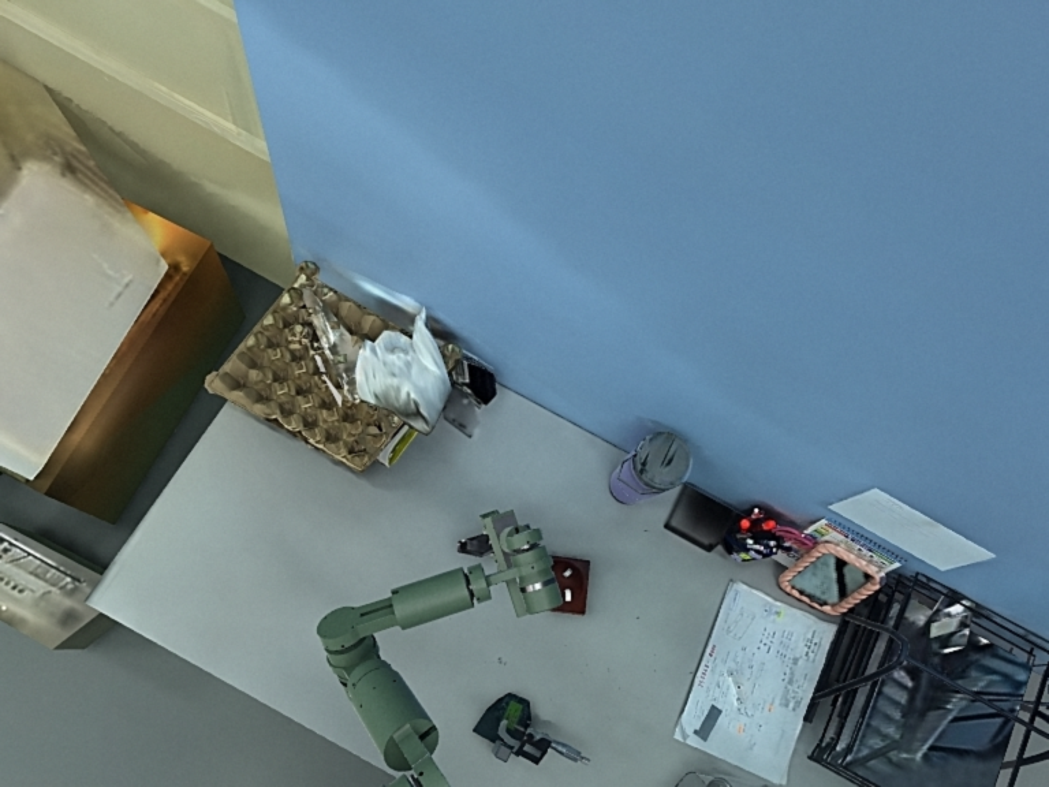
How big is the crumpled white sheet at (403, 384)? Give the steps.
Real size ≈ 19.2 cm
Opposite edges: (384, 330), (420, 432)
Apparent size = sqrt((420 - 384)^2 + (432 - 330)^2) = 108 px
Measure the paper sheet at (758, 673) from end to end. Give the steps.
Real size ≈ 30.6 cm
Opposite edges: (727, 760), (784, 606)
Apparent size = sqrt((784 - 727)^2 + (760 - 606)^2) = 164 px
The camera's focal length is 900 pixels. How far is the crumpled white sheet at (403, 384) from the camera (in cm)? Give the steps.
Depth = focal length * real size / apparent size = 900 * 19.2 / 108 = 160.0 cm
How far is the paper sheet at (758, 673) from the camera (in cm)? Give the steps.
Depth = focal length * real size / apparent size = 900 * 30.6 / 164 = 167.9 cm
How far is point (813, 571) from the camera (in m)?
1.702
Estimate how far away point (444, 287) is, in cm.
149.9
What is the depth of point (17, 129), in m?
1.987
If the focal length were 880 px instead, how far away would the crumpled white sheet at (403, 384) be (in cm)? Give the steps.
Depth = focal length * real size / apparent size = 880 * 19.2 / 108 = 156.4 cm
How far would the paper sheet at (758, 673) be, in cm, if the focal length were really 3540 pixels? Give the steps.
Depth = focal length * real size / apparent size = 3540 * 30.6 / 164 = 660.5 cm
